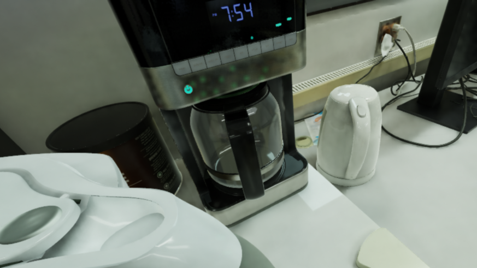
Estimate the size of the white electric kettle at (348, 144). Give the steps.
Real size ~ 22.9 cm
Opposite edges: (344, 178), (356, 84)
Apparent size = sqrt((356 - 344)**2 + (178 - 84)**2) = 95 px
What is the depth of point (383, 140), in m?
0.73
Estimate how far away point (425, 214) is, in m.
0.51
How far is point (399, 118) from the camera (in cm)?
82.2
